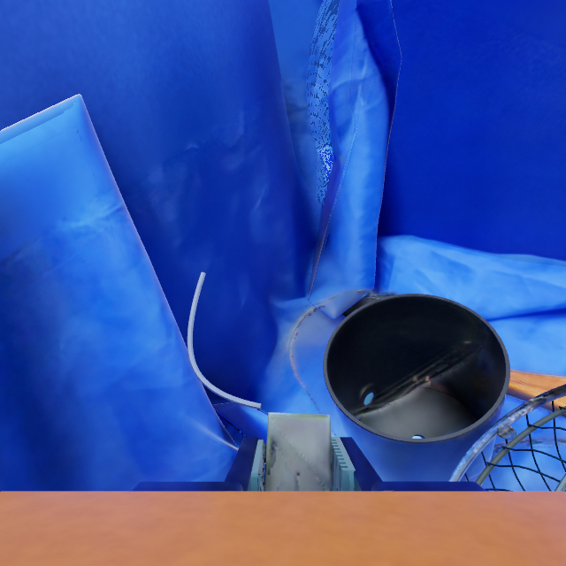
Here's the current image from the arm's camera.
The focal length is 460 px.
Prompt: Please identify which of pixel (398, 470) and pixel (346, 384) is nearest the camera.
1) pixel (398, 470) 2) pixel (346, 384)
Response: 1

Prompt: I'd like the distance from the camera to pixel (455, 324).
1) 0.20 m 2) 0.31 m
Response: 2

Prompt: How far apart, point to point, are pixel (346, 384) and pixel (398, 470)?
1) 0.05 m 2) 0.03 m 3) 0.08 m
Response: 3

Prompt: Which one is closer to the lens, pixel (496, 564) or pixel (191, 493), in this image?
1) pixel (191, 493) 2) pixel (496, 564)
Response: 2

Prompt: Distance between pixel (72, 556) and pixel (496, 564) please
1) 0.15 m 2) 0.10 m 3) 0.04 m 4) 0.06 m
Response: 4

